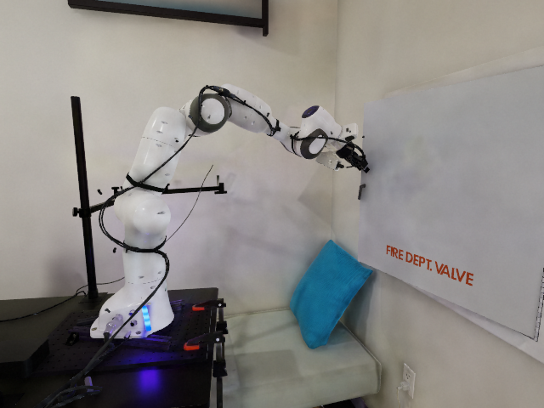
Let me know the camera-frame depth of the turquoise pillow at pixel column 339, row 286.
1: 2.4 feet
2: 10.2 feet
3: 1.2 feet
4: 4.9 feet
4
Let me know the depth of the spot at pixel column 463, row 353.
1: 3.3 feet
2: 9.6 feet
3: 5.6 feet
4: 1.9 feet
1
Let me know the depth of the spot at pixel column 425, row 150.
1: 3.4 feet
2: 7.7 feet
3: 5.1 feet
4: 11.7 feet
1
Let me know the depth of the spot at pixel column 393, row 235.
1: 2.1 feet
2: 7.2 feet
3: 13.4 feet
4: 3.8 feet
4
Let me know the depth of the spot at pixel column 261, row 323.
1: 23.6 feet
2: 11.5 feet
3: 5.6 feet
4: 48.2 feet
3
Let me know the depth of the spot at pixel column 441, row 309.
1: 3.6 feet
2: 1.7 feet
1
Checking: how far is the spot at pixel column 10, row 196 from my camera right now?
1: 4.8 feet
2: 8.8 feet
1
